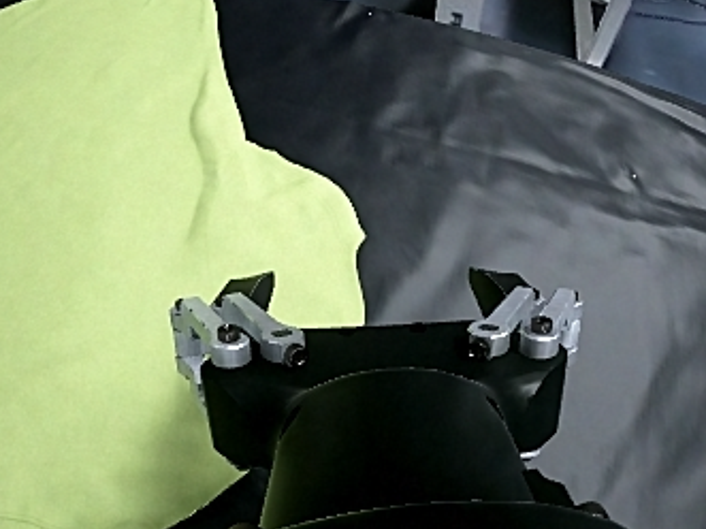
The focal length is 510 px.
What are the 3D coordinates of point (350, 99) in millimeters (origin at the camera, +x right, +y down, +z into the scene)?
(-2, -133, 393)

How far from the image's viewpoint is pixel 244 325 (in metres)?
0.14

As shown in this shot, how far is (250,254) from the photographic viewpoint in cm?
33.2

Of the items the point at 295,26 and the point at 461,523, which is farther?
the point at 295,26

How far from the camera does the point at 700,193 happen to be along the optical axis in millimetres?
357

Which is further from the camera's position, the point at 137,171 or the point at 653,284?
the point at 137,171

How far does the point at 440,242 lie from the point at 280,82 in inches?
7.58

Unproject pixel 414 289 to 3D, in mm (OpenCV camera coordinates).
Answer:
(40, 16, 328)

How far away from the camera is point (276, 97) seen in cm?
39.4

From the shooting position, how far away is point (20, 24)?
0.45 metres

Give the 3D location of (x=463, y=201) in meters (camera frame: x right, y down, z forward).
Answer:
(0.079, -0.044, 0.354)

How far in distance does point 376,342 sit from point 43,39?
51.5cm

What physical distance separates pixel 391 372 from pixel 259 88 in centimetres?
35.8

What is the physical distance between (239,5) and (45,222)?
28.2 cm

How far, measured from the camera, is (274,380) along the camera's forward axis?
0.12 m

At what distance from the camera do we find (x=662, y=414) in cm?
28.7

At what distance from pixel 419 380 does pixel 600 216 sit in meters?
0.32

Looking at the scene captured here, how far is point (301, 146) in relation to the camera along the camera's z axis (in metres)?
0.37

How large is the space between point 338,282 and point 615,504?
0.23 metres

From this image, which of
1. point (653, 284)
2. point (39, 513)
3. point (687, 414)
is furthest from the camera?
point (653, 284)

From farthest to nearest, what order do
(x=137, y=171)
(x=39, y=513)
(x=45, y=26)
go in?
(x=45, y=26)
(x=137, y=171)
(x=39, y=513)

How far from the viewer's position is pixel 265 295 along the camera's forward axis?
0.680 ft
